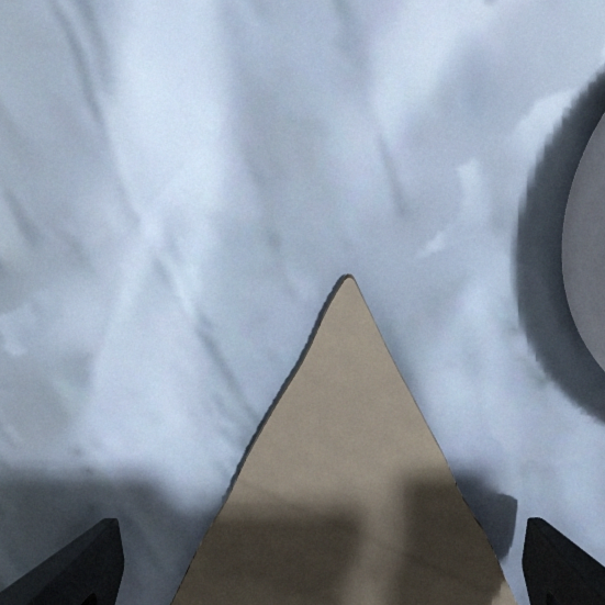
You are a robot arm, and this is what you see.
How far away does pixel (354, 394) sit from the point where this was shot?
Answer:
12.5 cm or so.
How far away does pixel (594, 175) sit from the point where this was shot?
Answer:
9.9 cm or so.
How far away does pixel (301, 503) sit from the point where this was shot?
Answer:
13.7 cm or so.
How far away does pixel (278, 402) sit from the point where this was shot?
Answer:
12.7 cm or so.
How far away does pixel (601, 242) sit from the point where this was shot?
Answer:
9.4 cm or so.
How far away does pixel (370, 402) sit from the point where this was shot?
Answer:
12.6 cm or so.
